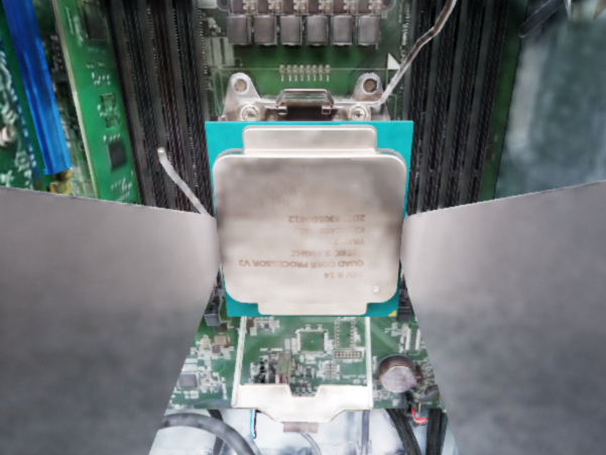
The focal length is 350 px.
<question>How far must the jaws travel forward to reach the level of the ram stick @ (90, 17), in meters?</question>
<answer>0.074 m</answer>
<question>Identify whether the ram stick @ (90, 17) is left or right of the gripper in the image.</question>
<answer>left</answer>
